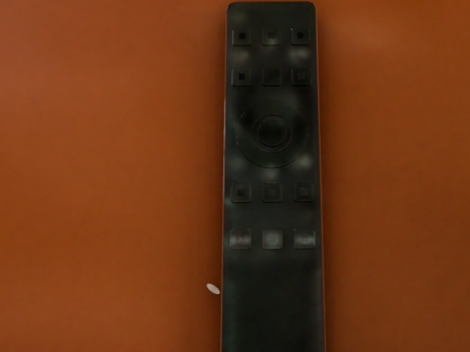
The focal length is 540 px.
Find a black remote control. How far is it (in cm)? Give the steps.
Location: (274, 191)
Edges: (222, 211), (321, 211)
Size in pixels = 321 - 222 = 99 px
Actual size ≈ 3.4 cm
Distance from the camera = focal length × actual size / size in pixels = 540 × 3.4 / 99 = 18.5 cm
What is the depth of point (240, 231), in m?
0.18
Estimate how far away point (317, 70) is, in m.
0.20
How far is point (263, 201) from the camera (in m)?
0.18
